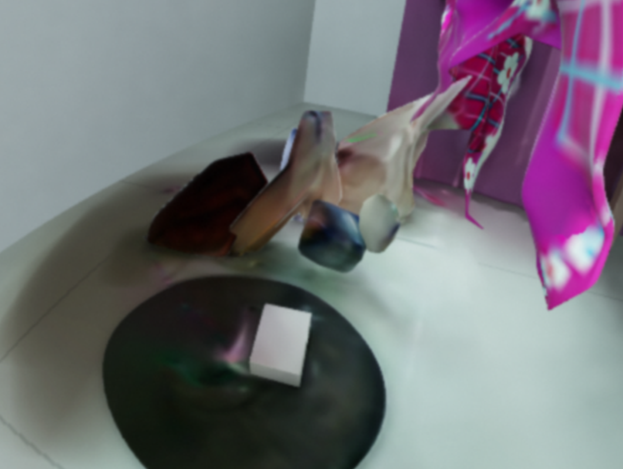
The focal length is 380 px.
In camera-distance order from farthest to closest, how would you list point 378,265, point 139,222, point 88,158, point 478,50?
point 88,158 > point 139,222 > point 378,265 > point 478,50

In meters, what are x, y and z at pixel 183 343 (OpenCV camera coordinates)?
(-0.170, 0.138, 0.462)

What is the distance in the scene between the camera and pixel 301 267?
634 mm

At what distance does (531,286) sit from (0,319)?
94.3cm

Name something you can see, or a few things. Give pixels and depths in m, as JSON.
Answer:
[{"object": "dark round board", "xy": [290, 442], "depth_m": 0.354}, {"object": "white box", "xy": [278, 343], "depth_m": 0.443}, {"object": "dark blue container", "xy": [338, 229], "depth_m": 0.538}]

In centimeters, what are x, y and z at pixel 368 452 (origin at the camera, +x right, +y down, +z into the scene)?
(5.4, 22.9, 34.9)

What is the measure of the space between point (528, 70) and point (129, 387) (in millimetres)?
953

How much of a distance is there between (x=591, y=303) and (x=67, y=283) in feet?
3.171

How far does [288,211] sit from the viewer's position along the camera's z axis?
1.928 ft

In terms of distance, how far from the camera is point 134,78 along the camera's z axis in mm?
822

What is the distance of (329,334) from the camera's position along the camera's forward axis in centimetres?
49.3

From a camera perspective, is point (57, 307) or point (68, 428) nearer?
point (68, 428)

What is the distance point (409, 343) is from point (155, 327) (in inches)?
13.93

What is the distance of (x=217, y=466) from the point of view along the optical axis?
1.061 ft

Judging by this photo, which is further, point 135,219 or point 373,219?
point 135,219

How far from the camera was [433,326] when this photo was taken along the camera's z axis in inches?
20.85

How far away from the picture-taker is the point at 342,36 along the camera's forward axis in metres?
1.514

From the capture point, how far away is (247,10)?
111.4cm
